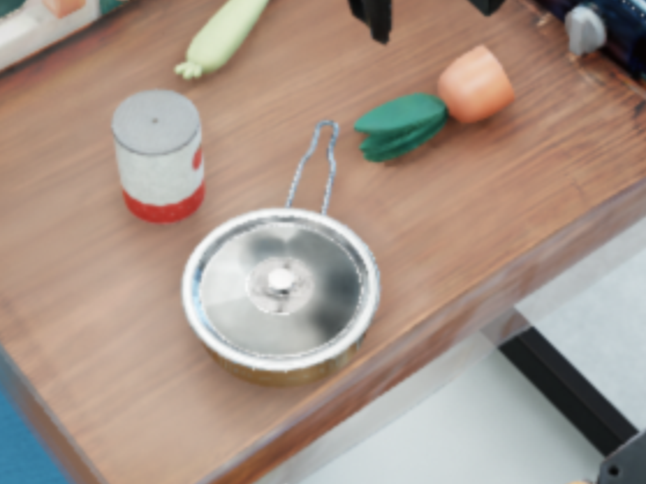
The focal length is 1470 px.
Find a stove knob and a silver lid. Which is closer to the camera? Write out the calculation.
Stove knob: pixel (575, 24), depth ~ 87.1 cm
Silver lid: pixel (276, 281), depth ~ 72.9 cm
Compare the depths: 72.9 < 87.1
Answer: silver lid
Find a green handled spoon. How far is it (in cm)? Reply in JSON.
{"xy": [216, 47], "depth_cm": 85.4}
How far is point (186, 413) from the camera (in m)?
0.72
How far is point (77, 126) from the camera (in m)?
0.83
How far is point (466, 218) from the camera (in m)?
0.81
